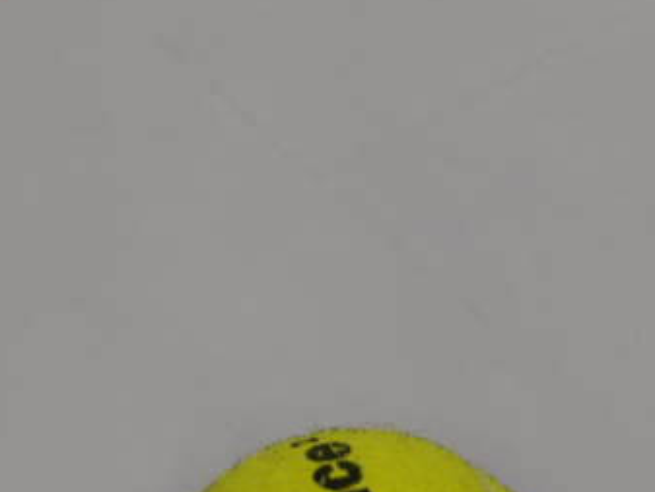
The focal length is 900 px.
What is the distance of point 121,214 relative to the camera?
0.243m

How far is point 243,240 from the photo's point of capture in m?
0.236

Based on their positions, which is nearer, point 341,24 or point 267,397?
point 267,397

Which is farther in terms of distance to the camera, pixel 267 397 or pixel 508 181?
pixel 508 181

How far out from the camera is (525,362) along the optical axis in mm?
209

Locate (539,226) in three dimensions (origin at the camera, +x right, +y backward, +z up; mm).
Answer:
(56, -241, 5)

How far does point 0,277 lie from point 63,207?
0.028 m

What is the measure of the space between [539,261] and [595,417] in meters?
0.048

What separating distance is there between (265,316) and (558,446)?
74 millimetres

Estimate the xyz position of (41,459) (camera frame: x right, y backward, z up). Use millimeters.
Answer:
(-61, -189, -46)

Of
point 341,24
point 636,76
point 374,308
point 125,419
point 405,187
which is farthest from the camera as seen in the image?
point 341,24

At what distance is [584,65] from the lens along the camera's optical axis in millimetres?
292

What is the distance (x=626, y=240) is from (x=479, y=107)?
0.065m

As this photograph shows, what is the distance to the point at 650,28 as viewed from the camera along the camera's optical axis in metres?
0.307

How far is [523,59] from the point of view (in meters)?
0.294

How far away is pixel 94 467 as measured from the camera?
18.8 cm

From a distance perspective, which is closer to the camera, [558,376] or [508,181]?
[558,376]

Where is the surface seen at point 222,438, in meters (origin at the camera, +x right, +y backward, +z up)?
(-0.023, -0.194, -0.042)

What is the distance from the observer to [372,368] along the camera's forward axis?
20.7 cm

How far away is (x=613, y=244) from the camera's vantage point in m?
0.236

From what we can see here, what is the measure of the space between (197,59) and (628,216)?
14.2 centimetres

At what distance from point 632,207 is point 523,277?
4.2cm

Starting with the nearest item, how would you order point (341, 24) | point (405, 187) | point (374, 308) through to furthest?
point (374, 308) < point (405, 187) < point (341, 24)
